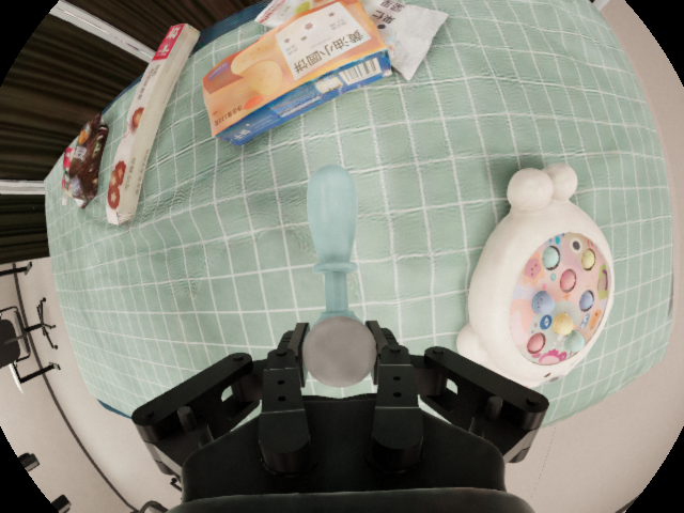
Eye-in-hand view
(1) The dark brown snack bag at (94,148) — depth? Reply in plain English.
Solution: I'd say 307mm.
(2) what is the distance from camera to the white mole toy at (564,253) minus the distance to the blue toy hammer at (339,358)
Reply in plain English.
Solution: It's 81mm deeper.
(3) Please estimate how far the blue toy hammer at (339,358) lies from the white mole toy at (564,253). Reply in plain English.
Solution: That's roughly 237mm.
(4) i need the depth for the spot at pixel (268,215)
Reply in plain English.
Solution: 285mm or so.
(5) Give the 3D distance separating the spot at pixel (602,202) and the dark brown snack bag at (94,148). Reply in plain English.
Solution: About 810mm, straight-line.
(6) So how far away from us is the spot at pixel (475,244) in this picture? Reply in plain English.
Solution: Close to 246mm.
